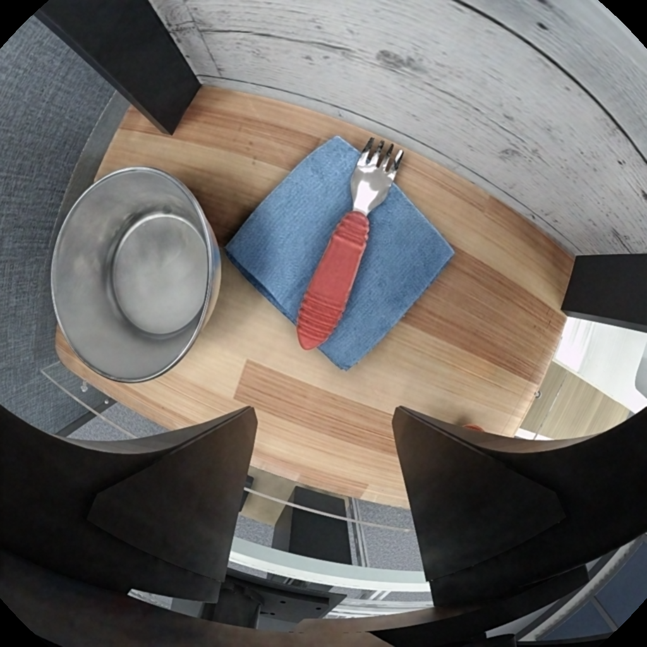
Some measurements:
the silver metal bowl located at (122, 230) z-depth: 16.4 cm
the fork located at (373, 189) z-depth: 16.1 cm
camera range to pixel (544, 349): 18.8 cm
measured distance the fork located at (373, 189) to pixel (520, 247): 11.9 cm
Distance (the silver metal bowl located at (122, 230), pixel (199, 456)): 18.0 cm
